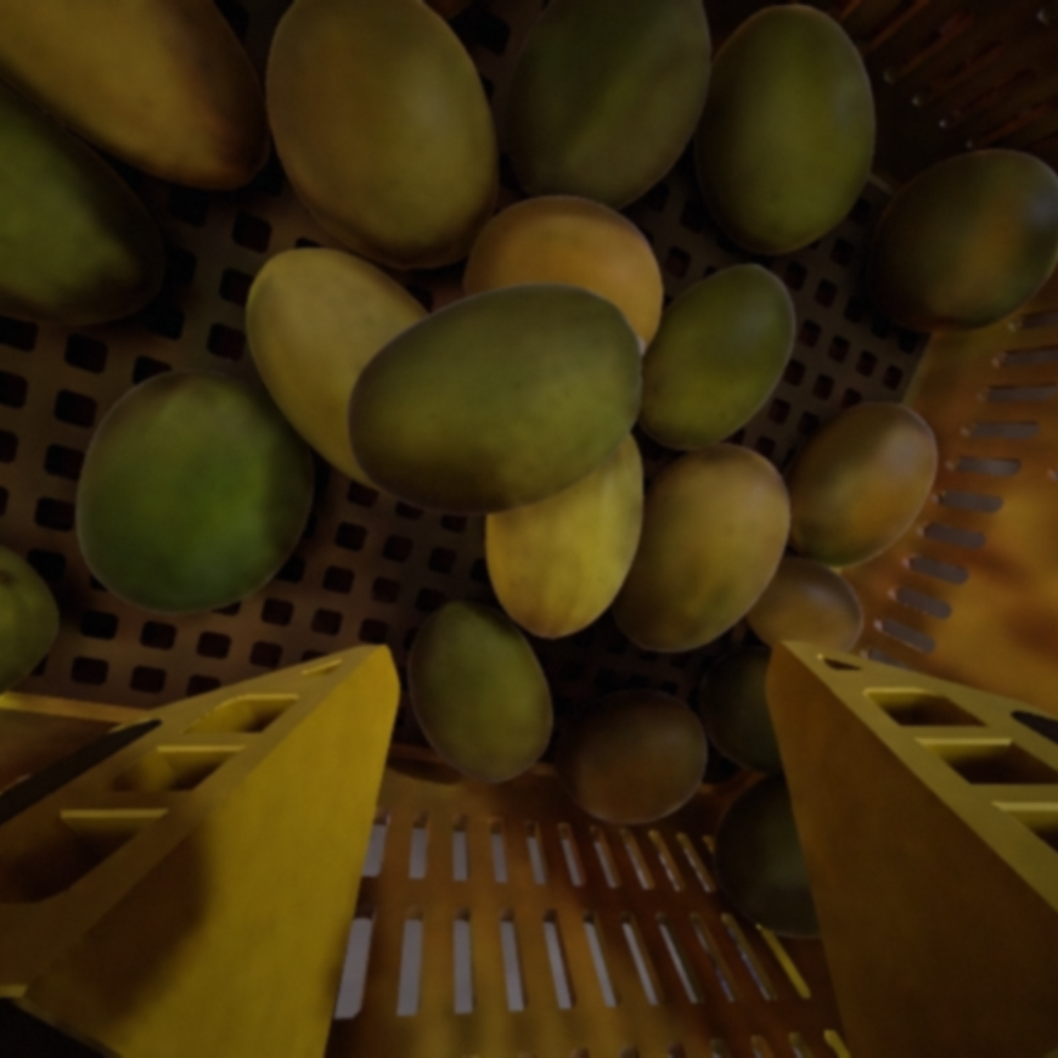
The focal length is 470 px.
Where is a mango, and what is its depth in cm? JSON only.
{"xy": [197, 502], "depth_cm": 13.1}
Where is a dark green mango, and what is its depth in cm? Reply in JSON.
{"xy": [463, 401], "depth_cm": 10.4}
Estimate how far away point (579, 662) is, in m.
0.23
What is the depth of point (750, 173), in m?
0.16
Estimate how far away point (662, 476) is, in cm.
19.4
